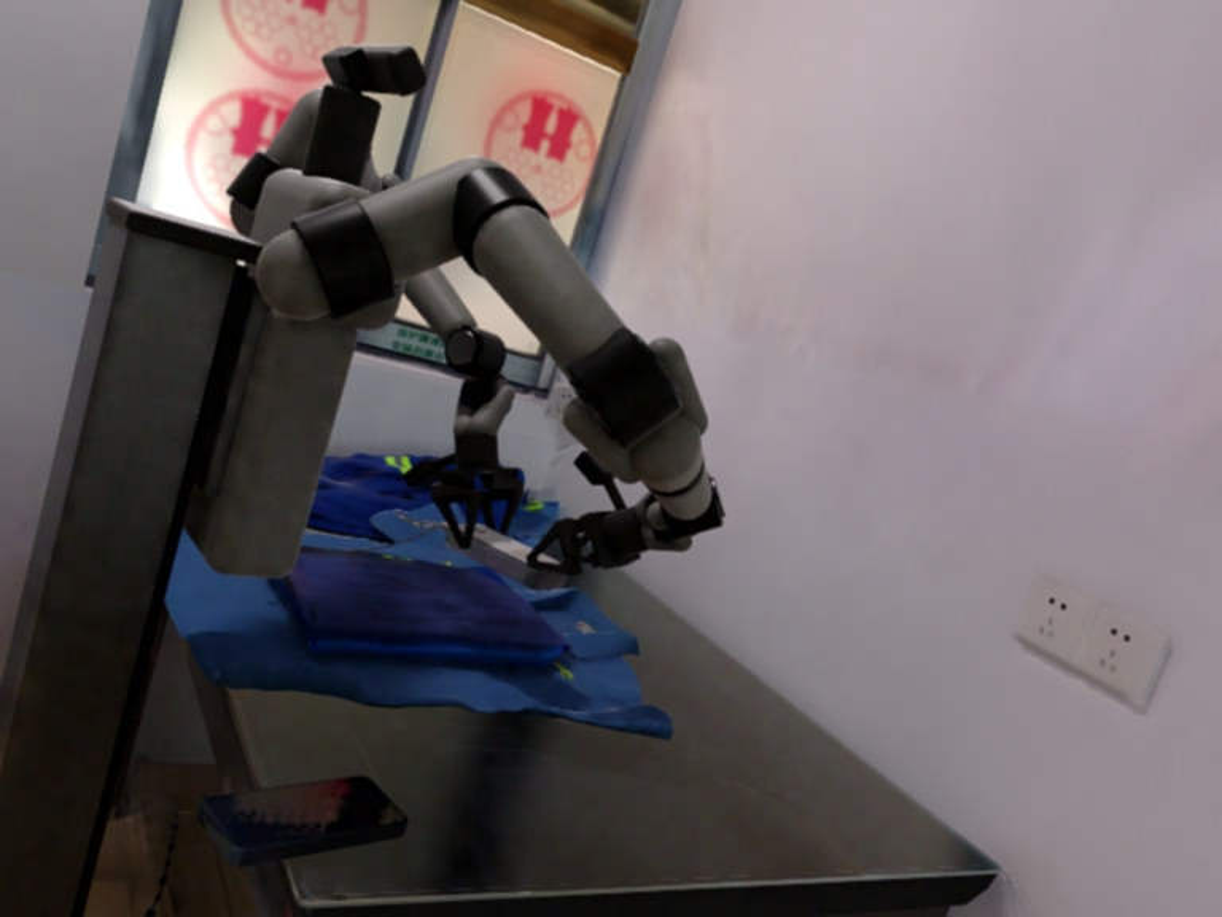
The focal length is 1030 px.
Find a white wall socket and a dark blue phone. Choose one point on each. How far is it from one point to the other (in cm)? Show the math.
White wall socket: at (1132, 675), depth ≈ 116.6 cm
Dark blue phone: at (242, 833), depth ≈ 83.4 cm
Offset in the image plane ≈ 88.8 cm
Depth offset = 116.6 - 83.4 = 33.2 cm
Distance = √(offset in the image plane² + depth offset²) = √(88.8² + 33.2²) = 94.8 cm
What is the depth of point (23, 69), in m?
1.73
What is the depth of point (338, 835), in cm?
87.4
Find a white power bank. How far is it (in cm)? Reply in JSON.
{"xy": [489, 546], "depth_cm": 129.8}
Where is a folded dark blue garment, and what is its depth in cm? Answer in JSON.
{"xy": [433, 607], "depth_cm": 141.0}
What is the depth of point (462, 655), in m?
1.32
